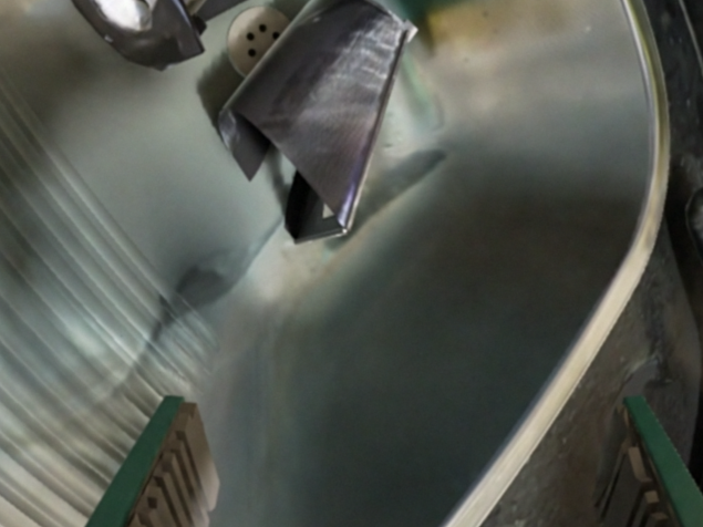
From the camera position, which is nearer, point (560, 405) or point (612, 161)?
point (560, 405)

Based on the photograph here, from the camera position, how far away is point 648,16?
0.290 meters

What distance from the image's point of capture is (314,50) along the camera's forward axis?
30.4cm

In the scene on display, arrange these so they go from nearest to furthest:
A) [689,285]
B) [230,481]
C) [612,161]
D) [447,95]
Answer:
1. [230,481]
2. [612,161]
3. [689,285]
4. [447,95]

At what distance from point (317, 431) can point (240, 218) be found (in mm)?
145

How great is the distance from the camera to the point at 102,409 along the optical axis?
0.231m

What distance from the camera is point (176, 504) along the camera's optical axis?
0.093 meters

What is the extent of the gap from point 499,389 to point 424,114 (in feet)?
0.776

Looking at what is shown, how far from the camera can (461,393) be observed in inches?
11.38

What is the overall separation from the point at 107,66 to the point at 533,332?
11.29 inches

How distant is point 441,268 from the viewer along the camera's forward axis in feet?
1.252

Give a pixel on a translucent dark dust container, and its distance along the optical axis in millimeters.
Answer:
(288, 96), 294 millimeters

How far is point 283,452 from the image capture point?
1.006 feet

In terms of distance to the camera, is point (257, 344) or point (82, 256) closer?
point (82, 256)

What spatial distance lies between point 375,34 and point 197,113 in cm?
12.3

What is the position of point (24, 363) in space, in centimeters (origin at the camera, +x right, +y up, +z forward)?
(-13.2, -4.1, 20.4)

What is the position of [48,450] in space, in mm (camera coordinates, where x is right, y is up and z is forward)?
(-120, -73, 197)

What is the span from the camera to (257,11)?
1.177 ft
